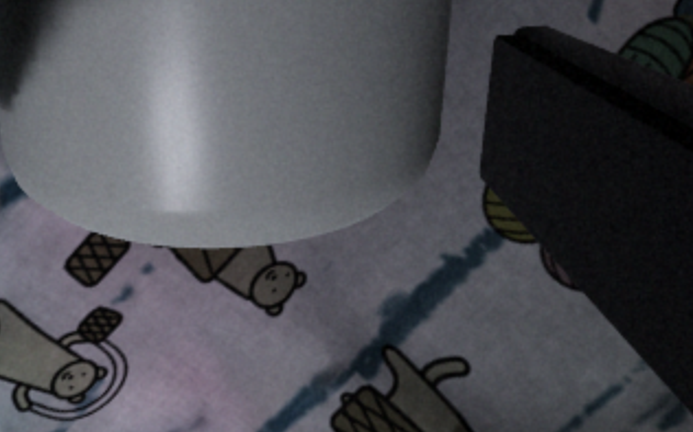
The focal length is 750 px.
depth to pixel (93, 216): 0.102 metres
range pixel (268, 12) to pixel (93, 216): 0.039 metres
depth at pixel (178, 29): 0.087 metres
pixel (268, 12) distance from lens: 0.088 metres
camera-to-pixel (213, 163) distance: 0.095 metres
